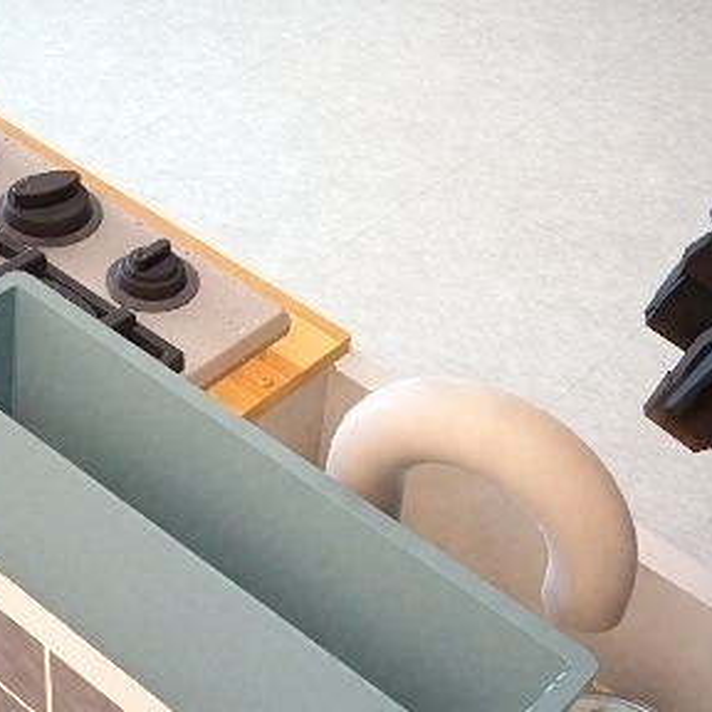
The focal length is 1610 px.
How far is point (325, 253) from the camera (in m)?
1.724
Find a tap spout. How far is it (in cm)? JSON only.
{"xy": [490, 426], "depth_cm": 46.5}
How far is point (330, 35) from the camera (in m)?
2.059
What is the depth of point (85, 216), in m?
0.850
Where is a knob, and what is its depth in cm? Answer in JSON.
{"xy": [45, 203], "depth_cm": 84.4}
